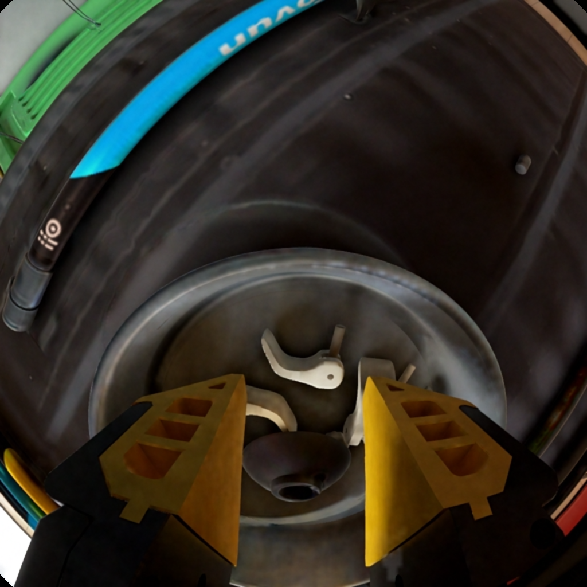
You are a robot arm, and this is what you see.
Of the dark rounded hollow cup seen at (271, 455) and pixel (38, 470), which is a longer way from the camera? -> That would be pixel (38, 470).
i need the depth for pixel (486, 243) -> Estimated at 112 mm.
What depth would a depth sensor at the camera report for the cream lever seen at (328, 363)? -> Approximately 98 mm.
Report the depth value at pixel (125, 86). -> Roughly 108 mm from the viewpoint.
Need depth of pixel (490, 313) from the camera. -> 115 mm or so.
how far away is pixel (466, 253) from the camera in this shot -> Somewhere near 112 mm.
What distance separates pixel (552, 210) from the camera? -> The depth is 112 mm.
